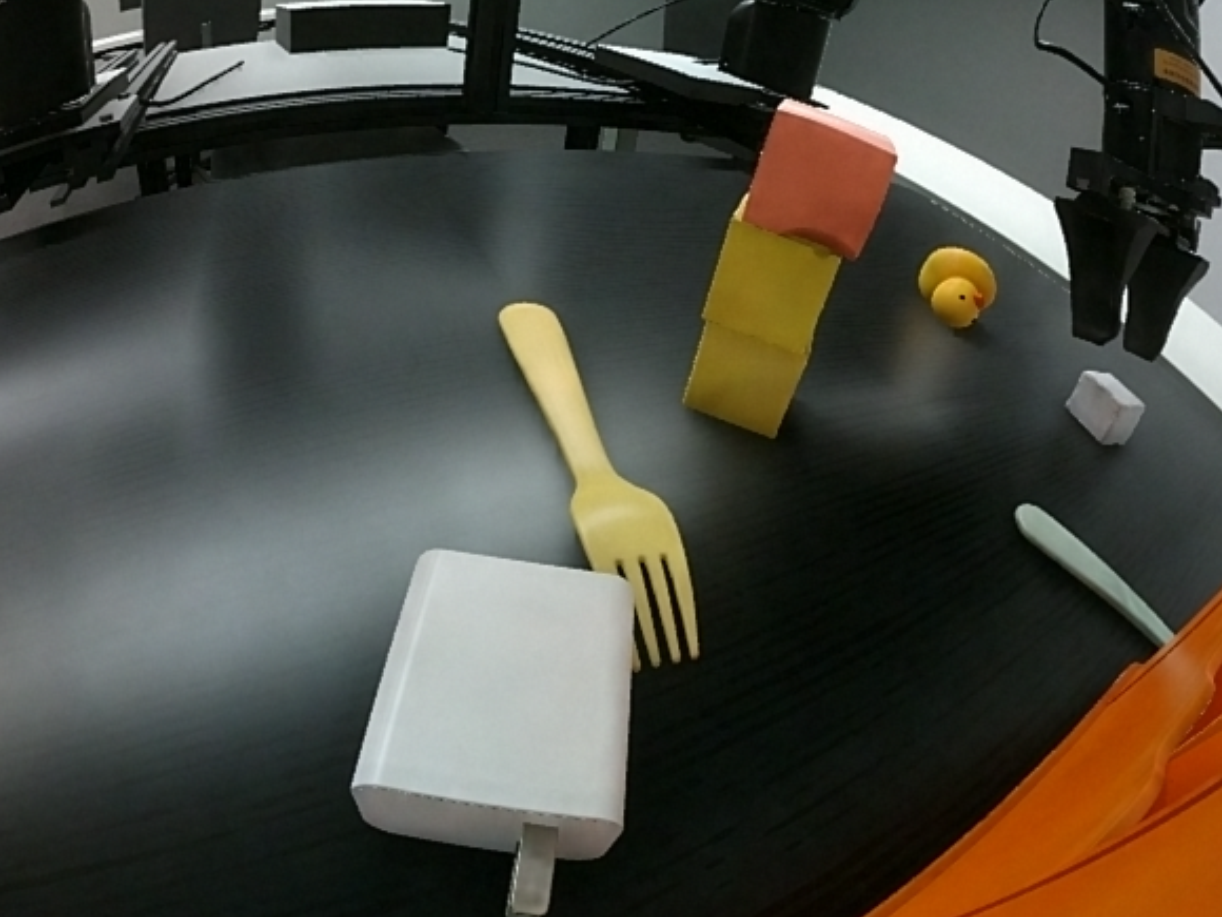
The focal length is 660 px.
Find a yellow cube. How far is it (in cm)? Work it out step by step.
Position in the image: (738, 363)
Opposite edges: (697, 353), (796, 386)
Apparent span = √((796 - 697)² + (386 - 353)²) = 104 px
Physical span ≈ 3.3 cm
Depth = focal length × physical span / apparent span = 660 × 3.3 / 104 = 20.9 cm
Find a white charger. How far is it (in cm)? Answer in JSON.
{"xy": [536, 707], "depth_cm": 10.5}
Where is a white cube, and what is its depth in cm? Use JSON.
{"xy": [1090, 399], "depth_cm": 26.5}
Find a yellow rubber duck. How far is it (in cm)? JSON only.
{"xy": [955, 287], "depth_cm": 30.4}
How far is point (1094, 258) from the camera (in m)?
0.228
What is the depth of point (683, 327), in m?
0.257
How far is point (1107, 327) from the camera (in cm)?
23.2
